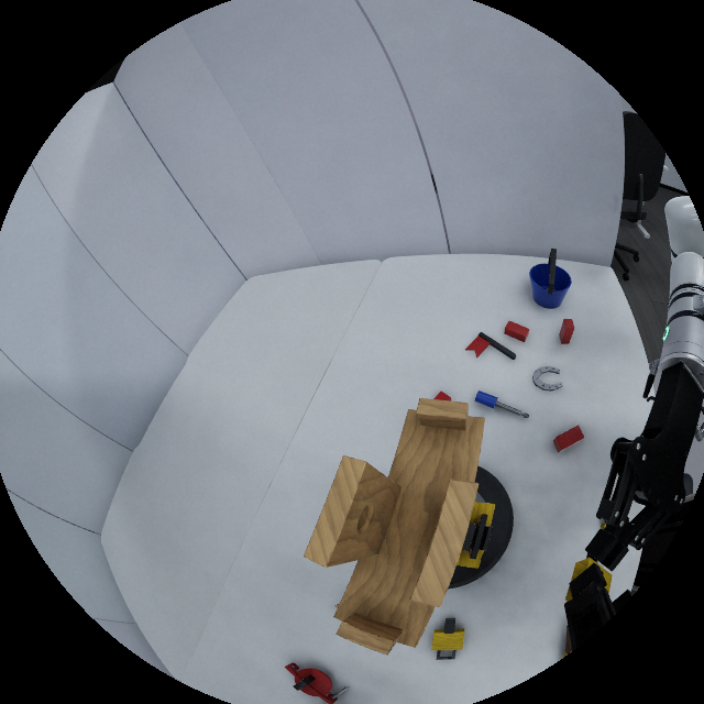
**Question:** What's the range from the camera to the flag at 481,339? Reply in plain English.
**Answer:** About 386 mm.

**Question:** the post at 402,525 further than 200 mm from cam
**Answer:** No

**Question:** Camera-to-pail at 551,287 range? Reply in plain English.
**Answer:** The depth is 323 mm.

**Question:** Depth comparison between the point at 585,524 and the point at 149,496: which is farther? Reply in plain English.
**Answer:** Probably the point at 149,496.

